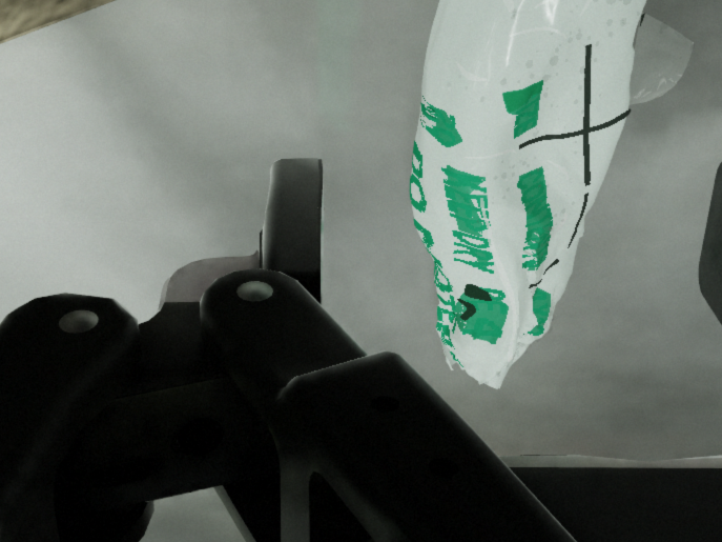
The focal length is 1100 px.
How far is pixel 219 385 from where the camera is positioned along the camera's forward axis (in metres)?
0.12

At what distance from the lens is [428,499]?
0.08 meters

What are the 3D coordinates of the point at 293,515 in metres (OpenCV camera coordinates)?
(-0.006, 0.023, 0.104)

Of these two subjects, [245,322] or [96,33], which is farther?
[96,33]

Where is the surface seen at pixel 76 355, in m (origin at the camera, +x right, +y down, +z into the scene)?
(-0.028, 0.008, 0.108)

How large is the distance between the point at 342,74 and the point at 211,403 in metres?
0.09

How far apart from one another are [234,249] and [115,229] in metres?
0.03

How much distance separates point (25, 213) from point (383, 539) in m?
0.15

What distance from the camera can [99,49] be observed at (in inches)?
7.27

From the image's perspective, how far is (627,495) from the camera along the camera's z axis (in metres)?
0.10

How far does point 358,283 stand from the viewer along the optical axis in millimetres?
245

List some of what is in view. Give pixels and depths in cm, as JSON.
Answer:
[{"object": "white plastic bag", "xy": [537, 58], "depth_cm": 16.0}]

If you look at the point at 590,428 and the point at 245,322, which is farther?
the point at 590,428

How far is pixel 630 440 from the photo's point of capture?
31.5 cm

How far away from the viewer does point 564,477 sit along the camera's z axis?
3.81 inches

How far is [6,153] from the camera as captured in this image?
20.5cm

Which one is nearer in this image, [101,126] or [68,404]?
[68,404]

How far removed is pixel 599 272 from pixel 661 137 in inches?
1.76
